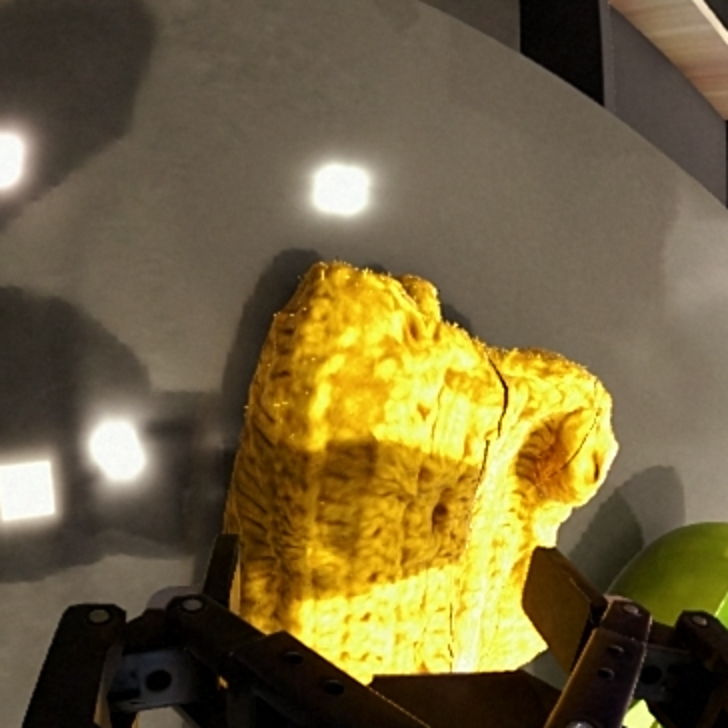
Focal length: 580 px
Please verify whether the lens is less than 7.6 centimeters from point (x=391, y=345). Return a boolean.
False

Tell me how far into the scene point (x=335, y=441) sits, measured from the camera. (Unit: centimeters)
That's 14.2 centimeters.

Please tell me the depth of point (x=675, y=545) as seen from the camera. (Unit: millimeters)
287 millimeters, roughly.

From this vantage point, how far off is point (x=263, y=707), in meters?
Looks like 0.081 meters.

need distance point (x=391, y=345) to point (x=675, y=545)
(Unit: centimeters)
Looks like 24.2 centimeters.

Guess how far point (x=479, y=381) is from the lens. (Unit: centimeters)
Somewhere near 15.8 centimeters.

